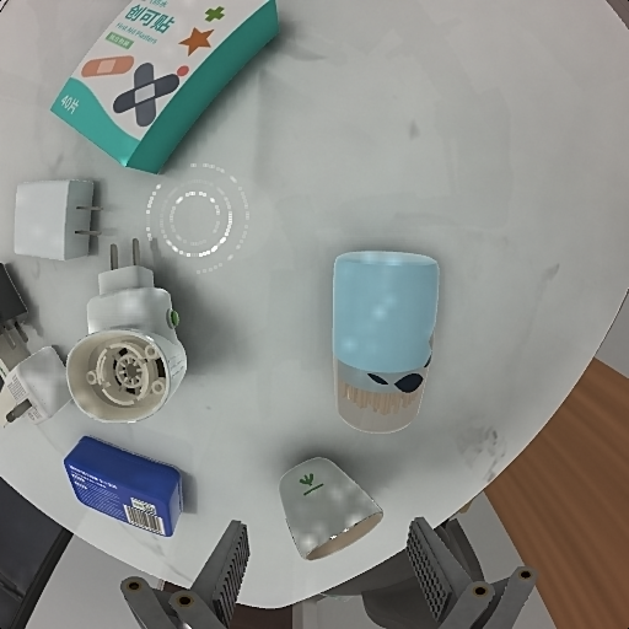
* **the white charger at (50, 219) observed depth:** 10.9 centimeters
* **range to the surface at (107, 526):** 21.5 centimeters
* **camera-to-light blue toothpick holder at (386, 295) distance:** 10.5 centimeters
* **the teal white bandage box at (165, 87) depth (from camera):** 8.9 centimeters
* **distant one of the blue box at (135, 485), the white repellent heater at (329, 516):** the blue box
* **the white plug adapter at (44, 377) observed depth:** 13.5 centimeters
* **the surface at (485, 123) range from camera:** 12.3 centimeters
